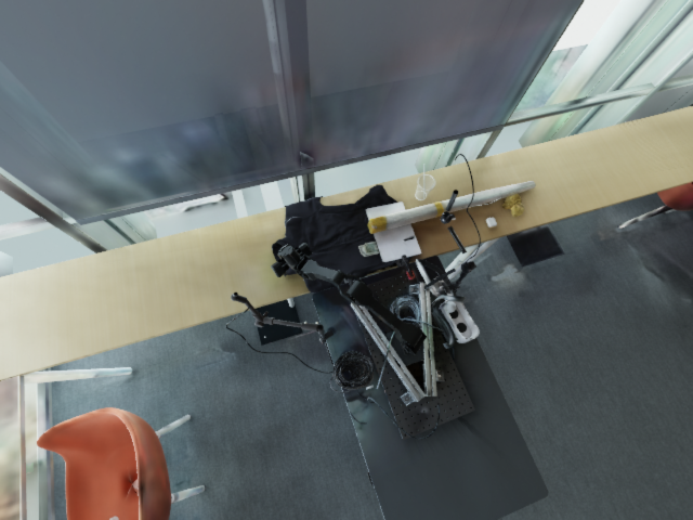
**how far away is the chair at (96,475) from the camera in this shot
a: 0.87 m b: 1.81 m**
b

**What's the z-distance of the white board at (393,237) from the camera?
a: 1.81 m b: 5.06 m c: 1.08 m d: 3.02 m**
a

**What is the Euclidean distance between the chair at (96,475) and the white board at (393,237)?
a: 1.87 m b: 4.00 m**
a

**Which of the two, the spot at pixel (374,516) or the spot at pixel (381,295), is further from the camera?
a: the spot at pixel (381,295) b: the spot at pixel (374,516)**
b

